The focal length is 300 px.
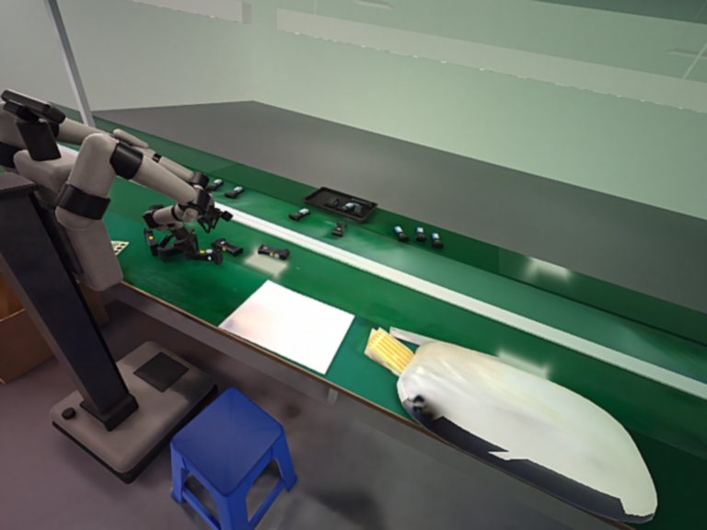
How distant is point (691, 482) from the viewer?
0.931m

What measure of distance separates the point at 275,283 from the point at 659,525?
57.58 inches

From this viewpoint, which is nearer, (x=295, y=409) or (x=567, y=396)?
(x=567, y=396)

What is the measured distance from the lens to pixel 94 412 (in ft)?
3.925

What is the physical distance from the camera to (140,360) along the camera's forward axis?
4.916 feet

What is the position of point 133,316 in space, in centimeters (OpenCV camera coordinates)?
(-145.5, 33.9, 195.6)

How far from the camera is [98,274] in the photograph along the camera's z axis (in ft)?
3.080

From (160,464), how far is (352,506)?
884 millimetres

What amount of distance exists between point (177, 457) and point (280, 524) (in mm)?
558

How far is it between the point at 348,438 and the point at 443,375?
862 mm

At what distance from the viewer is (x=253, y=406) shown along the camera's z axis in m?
1.139

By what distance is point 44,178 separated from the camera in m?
0.761

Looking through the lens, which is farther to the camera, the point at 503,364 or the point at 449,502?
the point at 449,502

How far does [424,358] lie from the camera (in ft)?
3.421

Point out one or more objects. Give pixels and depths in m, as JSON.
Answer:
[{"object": "blue stool", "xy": [241, 455], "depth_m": 1.000}, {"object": "white sheet", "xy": [290, 318], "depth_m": 1.201}, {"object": "black tray", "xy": [318, 197], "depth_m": 2.235}]

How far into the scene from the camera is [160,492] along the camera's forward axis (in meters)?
1.252

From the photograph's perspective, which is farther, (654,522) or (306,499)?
(306,499)

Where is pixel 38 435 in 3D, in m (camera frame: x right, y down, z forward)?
(-1.434, 0.777, 1.343)
